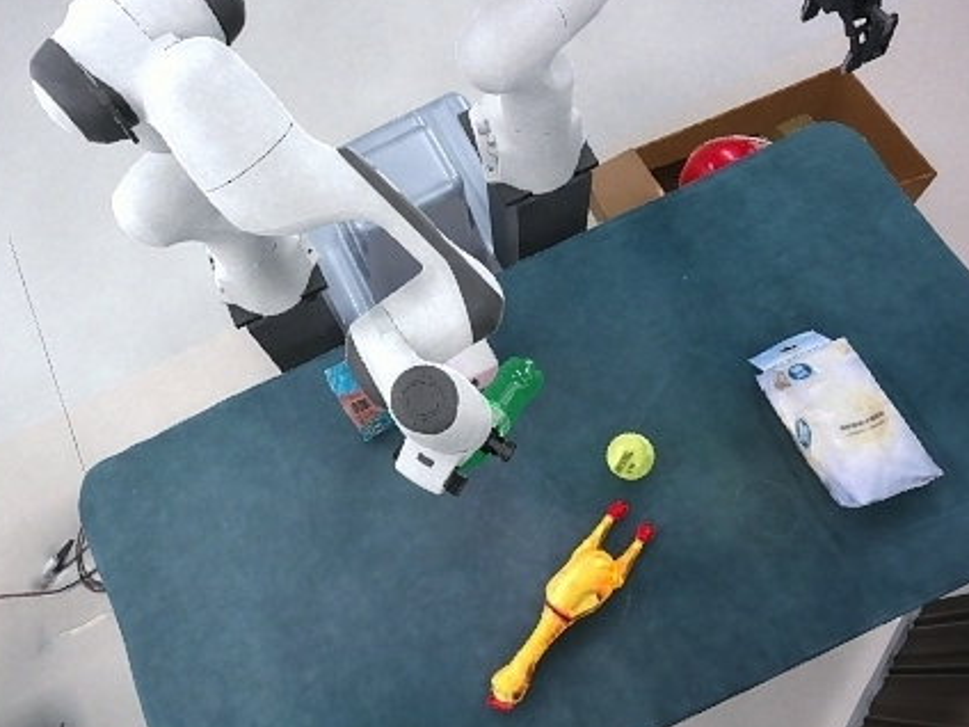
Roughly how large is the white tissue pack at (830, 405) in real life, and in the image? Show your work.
Physical span: about 26.3 cm
Edges: (783, 340), (894, 493)
Span in pixels = sqrt((894 - 783)^2 + (493 - 340)^2) = 189 px
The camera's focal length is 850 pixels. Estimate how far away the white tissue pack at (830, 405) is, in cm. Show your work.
Distance = focal length * physical span / span in pixels = 850 * 26.3 / 189 = 118.3 cm
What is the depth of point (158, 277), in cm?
235.7
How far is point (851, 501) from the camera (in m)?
1.160
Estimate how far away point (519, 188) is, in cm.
142.8
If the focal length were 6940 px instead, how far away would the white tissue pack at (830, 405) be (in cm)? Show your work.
Distance = focal length * physical span / span in pixels = 6940 * 26.3 / 189 = 965.7 cm
